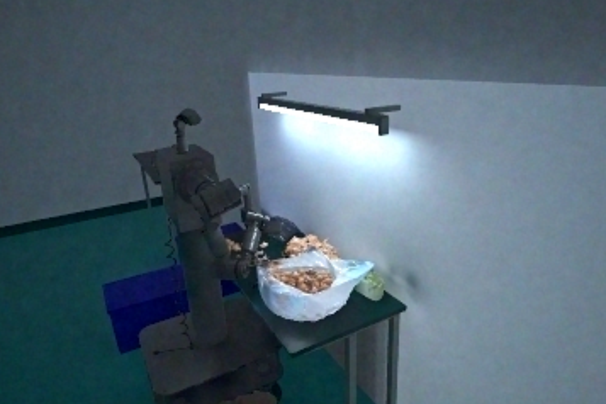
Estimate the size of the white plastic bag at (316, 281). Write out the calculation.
True size ~ 45.6 cm
Endpoints: (263, 298), (373, 265)
Apparent size = sqrt((373 - 263)**2 + (298 - 265)**2) = 115 px
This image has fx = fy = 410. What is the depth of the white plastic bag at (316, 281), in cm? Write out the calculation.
Distance = focal length * true size / apparent size = 410 * 45.6 / 115 = 162.6 cm
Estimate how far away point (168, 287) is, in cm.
256.3
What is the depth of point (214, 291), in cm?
187.5
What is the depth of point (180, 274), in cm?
271.3
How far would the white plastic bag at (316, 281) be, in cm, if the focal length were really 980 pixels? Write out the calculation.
Distance = focal length * true size / apparent size = 980 * 45.6 / 115 = 388.6 cm
